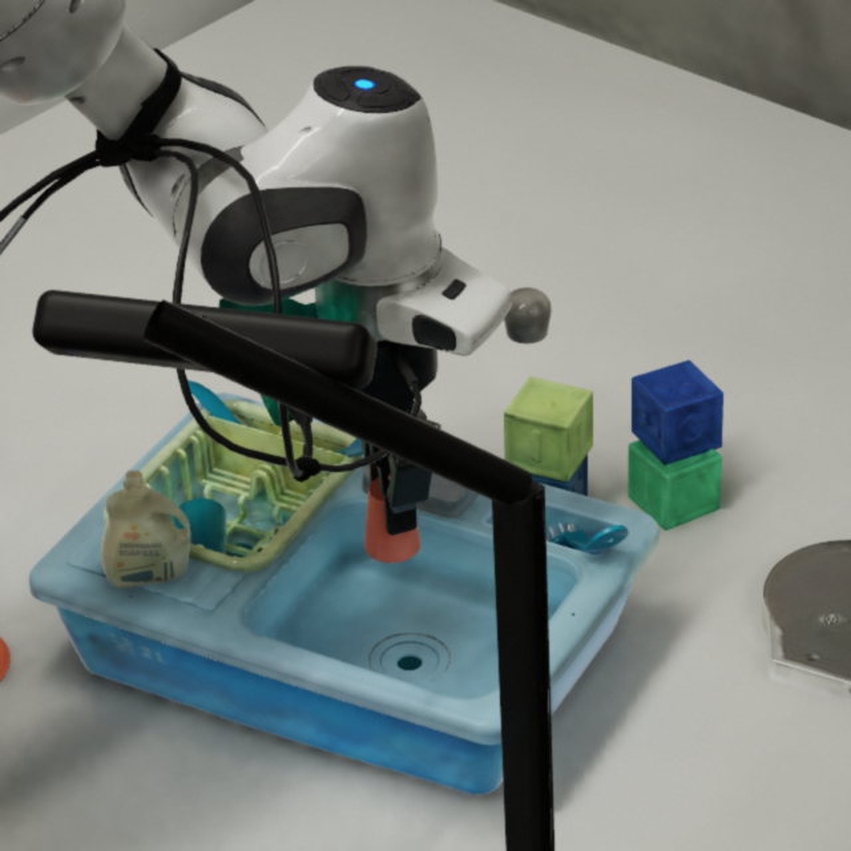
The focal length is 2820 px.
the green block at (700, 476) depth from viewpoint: 2.2 m.
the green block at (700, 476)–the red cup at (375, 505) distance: 0.3 m.
